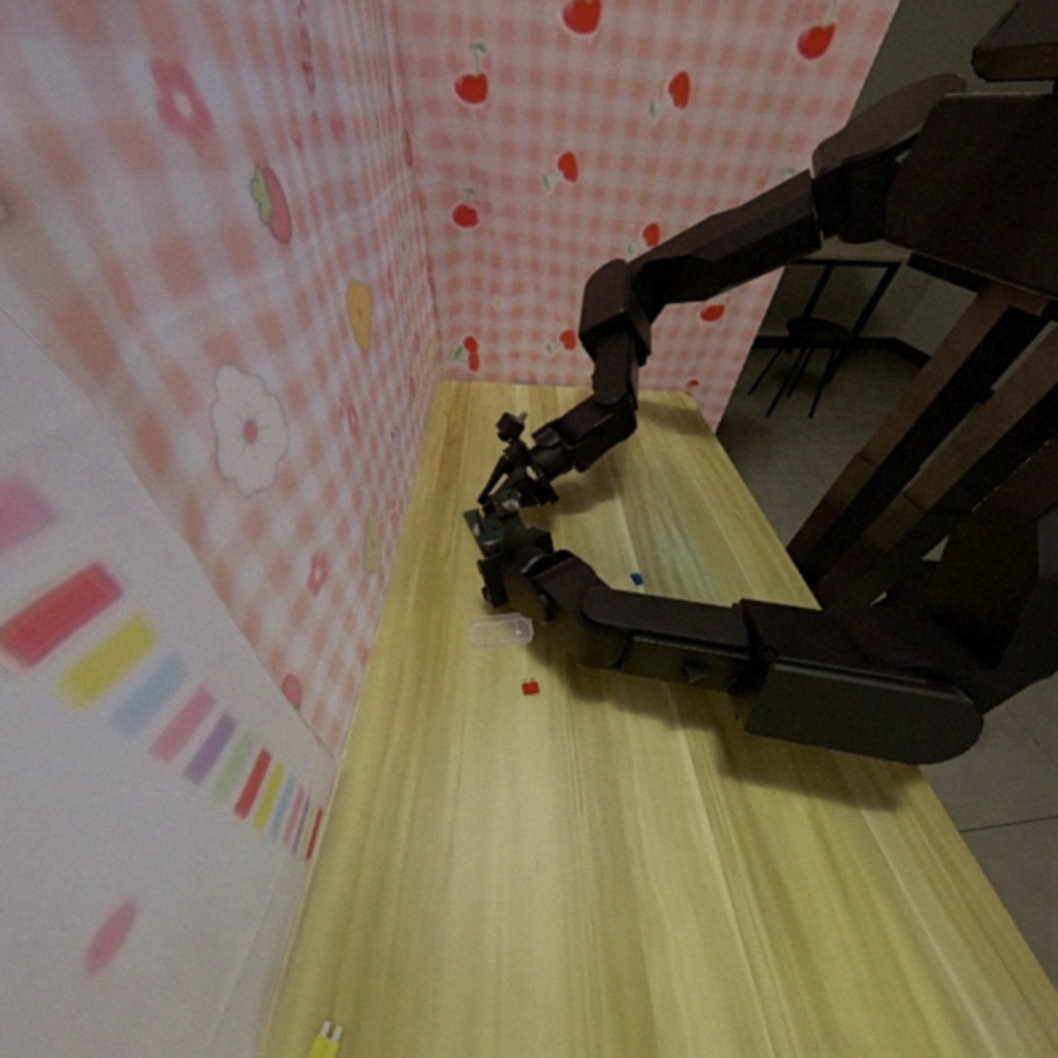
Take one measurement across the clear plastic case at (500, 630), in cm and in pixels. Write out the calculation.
Physical span ≈ 7.9 cm
Endpoints: (469, 634), (532, 627)
Span in pixels = √((532 − 469)² + (634 − 627)²) = 63 px
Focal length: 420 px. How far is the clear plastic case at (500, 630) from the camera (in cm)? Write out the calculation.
Distance from the camera = focal length × physical span / span in pixels = 420 × 7.9 / 63 = 52.7 cm
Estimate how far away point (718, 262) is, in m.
0.595
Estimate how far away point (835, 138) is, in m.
0.510
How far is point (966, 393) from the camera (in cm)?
53.9
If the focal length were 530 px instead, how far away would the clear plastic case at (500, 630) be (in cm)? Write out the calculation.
Distance from the camera = focal length × physical span / span in pixels = 530 × 7.9 / 63 = 66.5 cm
